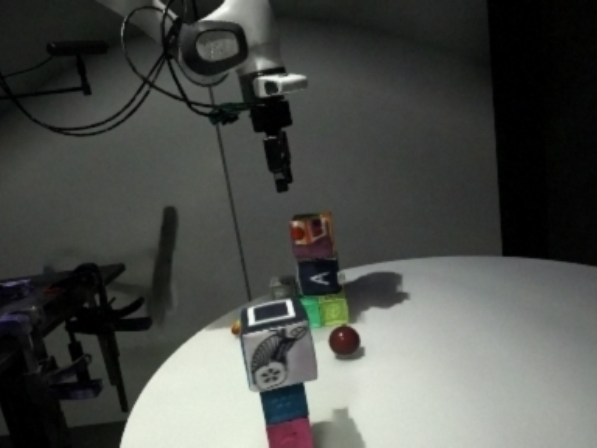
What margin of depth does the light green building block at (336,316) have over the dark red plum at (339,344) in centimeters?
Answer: 14 cm
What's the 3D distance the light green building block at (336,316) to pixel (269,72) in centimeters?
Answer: 48 cm
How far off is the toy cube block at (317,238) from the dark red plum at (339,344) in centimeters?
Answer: 21 cm
